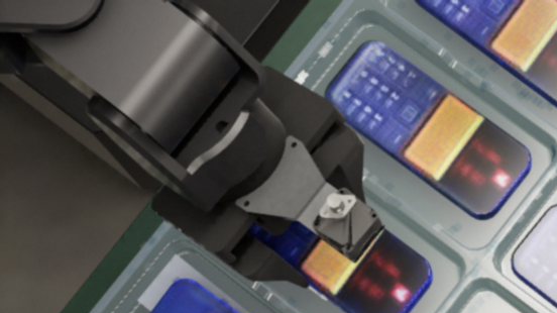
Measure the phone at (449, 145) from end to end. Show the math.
True size ≈ 12.9 cm
Edges: (342, 66), (513, 192)
Size in the image = √((513 - 342)² + (192 - 66)²) = 212 px
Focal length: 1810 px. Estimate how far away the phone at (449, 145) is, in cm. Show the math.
Distance from the camera = focal length · true size / size in the image = 1810 · 12.9 / 212 = 110.1 cm
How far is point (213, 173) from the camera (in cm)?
92.5
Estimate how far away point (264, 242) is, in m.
1.04
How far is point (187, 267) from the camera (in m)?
1.08
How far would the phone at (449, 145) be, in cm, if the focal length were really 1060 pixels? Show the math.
Distance from the camera = focal length · true size / size in the image = 1060 · 12.9 / 212 = 64.5 cm
